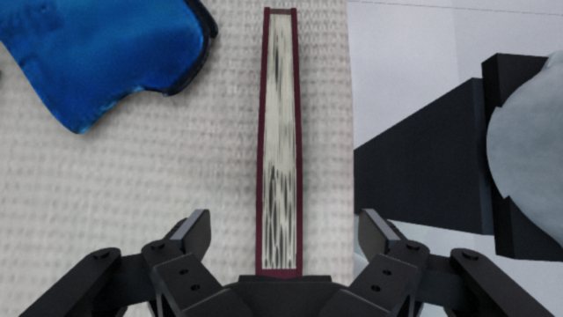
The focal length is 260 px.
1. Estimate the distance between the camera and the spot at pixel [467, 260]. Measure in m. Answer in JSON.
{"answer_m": 0.092}
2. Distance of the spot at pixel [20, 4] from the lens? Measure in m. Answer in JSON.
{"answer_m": 0.202}
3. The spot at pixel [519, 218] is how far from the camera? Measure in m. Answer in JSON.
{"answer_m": 0.198}
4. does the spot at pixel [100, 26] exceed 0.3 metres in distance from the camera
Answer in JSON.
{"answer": false}
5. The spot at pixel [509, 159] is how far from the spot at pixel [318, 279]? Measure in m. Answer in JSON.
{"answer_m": 0.200}
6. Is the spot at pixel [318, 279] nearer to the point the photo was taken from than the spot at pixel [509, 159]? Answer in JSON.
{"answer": true}
